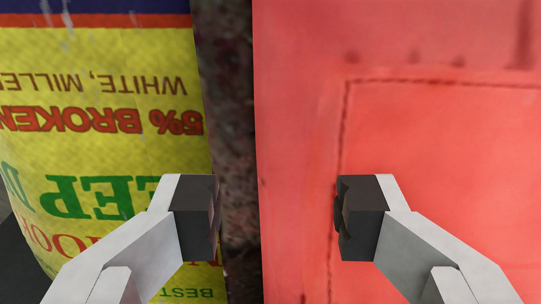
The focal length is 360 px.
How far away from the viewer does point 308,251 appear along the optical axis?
0.448 ft

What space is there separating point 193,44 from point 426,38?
81 mm

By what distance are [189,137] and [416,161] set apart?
93 millimetres

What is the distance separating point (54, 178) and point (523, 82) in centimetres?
19.1

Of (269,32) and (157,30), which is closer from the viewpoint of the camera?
(269,32)

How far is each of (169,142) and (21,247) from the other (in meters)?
0.35

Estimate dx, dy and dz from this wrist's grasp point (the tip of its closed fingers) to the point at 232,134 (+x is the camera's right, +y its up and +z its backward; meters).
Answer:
(-0.015, 0.017, -0.018)

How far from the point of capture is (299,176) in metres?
0.12

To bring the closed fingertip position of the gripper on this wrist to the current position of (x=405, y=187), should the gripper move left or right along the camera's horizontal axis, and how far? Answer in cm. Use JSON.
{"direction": "right", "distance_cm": 4.4}

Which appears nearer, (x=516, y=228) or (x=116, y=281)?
(x=116, y=281)

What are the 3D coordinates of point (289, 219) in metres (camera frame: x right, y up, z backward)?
(0.007, -0.025, -0.130)

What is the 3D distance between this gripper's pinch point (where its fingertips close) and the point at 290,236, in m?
0.04

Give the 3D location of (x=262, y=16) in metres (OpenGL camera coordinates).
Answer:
(-0.002, 0.037, -0.097)

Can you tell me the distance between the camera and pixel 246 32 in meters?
0.10

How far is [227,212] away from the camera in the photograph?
139 mm

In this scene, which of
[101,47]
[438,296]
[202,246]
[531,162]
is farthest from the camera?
[101,47]

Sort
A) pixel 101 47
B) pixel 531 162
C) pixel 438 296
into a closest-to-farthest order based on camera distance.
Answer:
pixel 438 296 → pixel 531 162 → pixel 101 47

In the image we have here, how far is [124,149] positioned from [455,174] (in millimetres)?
134

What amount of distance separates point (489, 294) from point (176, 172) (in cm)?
13.4

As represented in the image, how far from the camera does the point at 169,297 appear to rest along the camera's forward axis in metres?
0.22

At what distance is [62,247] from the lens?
7.86 inches

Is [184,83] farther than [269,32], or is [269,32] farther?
[184,83]

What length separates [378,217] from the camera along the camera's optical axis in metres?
0.09

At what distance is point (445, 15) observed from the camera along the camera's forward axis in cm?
9.5

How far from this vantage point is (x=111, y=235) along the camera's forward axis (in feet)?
0.25

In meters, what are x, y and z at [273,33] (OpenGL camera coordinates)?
(0.001, 0.033, -0.099)

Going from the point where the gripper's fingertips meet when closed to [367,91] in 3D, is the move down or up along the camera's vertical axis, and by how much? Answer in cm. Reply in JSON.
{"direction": "up", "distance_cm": 2.9}
